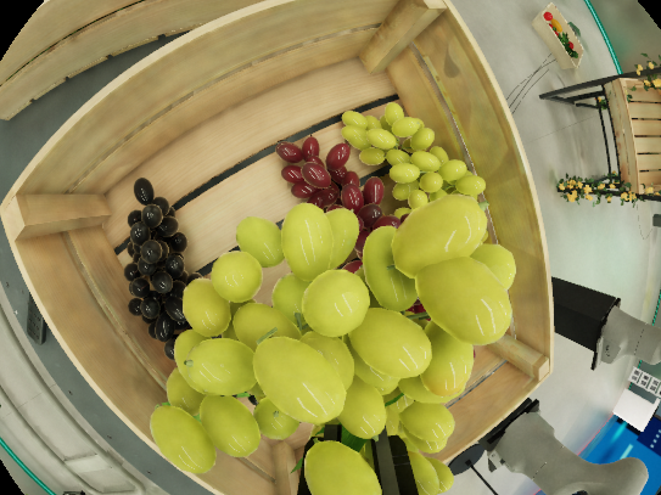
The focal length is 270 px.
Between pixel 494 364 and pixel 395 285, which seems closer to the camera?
pixel 395 285

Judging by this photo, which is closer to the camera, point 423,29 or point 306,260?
point 306,260

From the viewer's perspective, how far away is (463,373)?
67 millimetres

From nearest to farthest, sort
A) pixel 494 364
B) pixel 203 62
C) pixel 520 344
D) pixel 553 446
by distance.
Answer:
pixel 203 62 → pixel 520 344 → pixel 494 364 → pixel 553 446

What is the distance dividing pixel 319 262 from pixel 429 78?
9.10 inches

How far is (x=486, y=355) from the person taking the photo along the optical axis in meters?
0.318

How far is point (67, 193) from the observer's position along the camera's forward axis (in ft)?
0.531

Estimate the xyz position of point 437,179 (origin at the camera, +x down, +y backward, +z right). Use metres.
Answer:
(-0.060, -0.219, 0.093)

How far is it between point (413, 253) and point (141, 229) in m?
0.201

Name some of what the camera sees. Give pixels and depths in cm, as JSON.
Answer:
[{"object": "wooden crate", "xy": [628, 163], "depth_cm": 53.9}]

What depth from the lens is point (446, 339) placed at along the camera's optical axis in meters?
0.073

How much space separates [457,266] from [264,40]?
0.198m

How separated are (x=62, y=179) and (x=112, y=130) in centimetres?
6.2

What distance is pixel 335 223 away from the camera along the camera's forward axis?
0.332ft

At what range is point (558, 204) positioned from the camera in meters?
0.990

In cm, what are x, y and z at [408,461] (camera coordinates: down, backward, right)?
(7.5, -7.1, 2.7)

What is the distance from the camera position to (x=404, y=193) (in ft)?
0.817

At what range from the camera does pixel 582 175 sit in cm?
102.3
